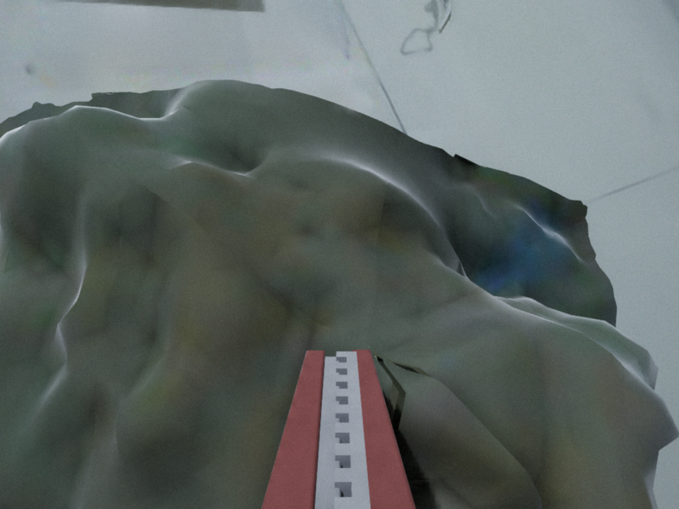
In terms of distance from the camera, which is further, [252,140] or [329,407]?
[252,140]

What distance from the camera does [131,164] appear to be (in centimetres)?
9.5

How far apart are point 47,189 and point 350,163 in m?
0.087

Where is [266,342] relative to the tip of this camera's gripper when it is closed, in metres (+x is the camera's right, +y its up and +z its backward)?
(-0.016, 0.009, -0.005)

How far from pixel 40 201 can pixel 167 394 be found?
7.4 centimetres

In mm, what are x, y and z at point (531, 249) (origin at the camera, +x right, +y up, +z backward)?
(117, 3, -220)

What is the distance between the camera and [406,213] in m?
0.109

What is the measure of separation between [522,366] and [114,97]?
0.195 m

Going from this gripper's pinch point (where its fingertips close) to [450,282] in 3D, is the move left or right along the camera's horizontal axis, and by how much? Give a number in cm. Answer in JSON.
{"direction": "right", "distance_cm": 3.0}

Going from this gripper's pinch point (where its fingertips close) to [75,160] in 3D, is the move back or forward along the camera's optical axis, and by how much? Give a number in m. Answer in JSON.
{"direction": "forward", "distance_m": 0.020}

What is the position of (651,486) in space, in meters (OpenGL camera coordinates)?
(0.063, -0.047, -0.073)

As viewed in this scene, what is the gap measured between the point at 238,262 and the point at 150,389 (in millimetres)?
31

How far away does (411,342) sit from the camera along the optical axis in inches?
2.96

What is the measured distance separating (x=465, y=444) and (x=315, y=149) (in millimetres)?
101

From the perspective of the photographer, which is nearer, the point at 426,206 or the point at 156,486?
the point at 156,486

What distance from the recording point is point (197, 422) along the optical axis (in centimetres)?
7.1

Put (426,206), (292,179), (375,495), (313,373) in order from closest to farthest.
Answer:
(375,495) < (313,373) < (292,179) < (426,206)

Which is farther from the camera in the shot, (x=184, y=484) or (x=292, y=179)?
(x=292, y=179)

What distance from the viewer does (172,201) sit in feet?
0.286

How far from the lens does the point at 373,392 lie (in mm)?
60

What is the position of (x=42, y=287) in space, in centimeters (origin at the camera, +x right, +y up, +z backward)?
(-9.4, -1.0, -11.4)

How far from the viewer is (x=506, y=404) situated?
0.210 feet

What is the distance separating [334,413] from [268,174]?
3.12 inches

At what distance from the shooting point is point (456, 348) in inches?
2.62

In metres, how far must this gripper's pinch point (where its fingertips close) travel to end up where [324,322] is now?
0.018

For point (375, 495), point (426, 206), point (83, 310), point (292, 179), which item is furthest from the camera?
point (426, 206)

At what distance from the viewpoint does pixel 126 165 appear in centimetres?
9.4
